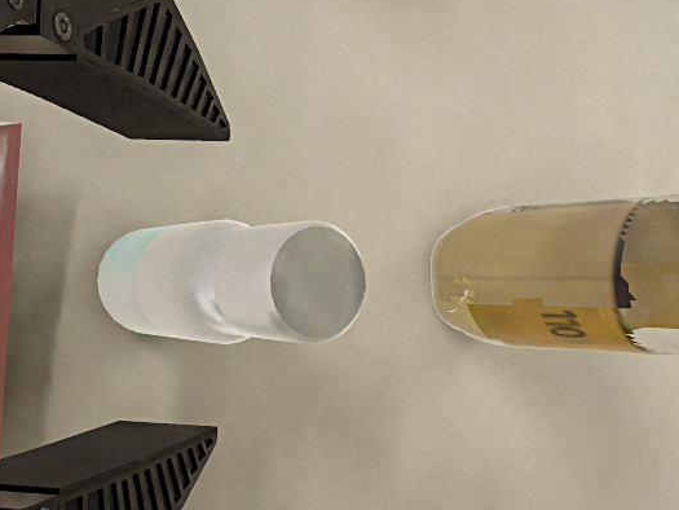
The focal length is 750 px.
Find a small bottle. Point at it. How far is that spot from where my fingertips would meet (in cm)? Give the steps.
Where the fingertips would meet: at (189, 282), depth ≈ 20.5 cm
Small bottle: at (161, 268), depth ≈ 21.0 cm
Forward = object depth − fingertip depth = 21.0 − 20.5 = 0.5 cm
Right of the fingertips ≈ -1.0 cm
Down from the fingertips ≈ -0.4 cm
Straight-line distance = √(forward² + right² + down²) = √(0.5² + (-1.0)² + (-0.4)²) = 1.2 cm
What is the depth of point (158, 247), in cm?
21.6
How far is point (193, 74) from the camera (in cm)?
17.5
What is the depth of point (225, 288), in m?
0.187
